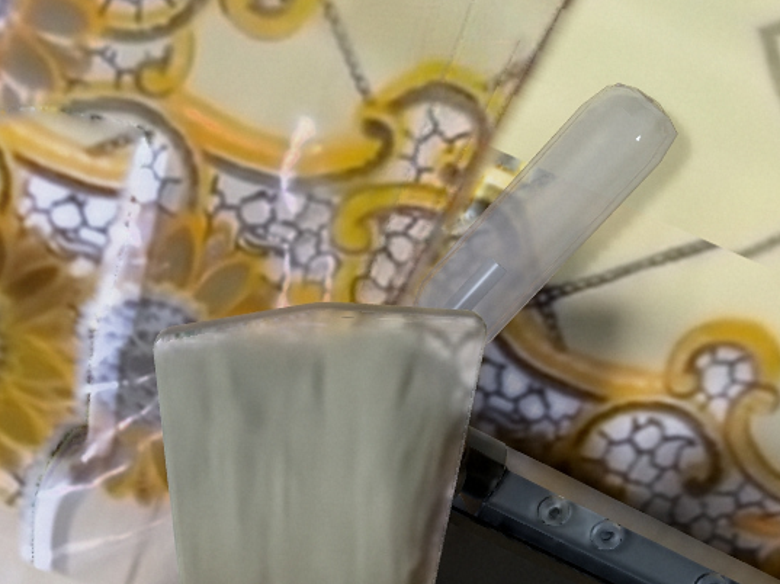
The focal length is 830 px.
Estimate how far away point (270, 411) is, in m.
0.13
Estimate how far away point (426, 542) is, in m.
0.14
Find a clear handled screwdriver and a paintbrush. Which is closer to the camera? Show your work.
Clear handled screwdriver: at (500, 243), depth ≈ 19.1 cm
Paintbrush: at (289, 549), depth ≈ 13.7 cm
Comparison: 13.7 < 19.1
Closer: paintbrush
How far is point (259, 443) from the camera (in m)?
0.13
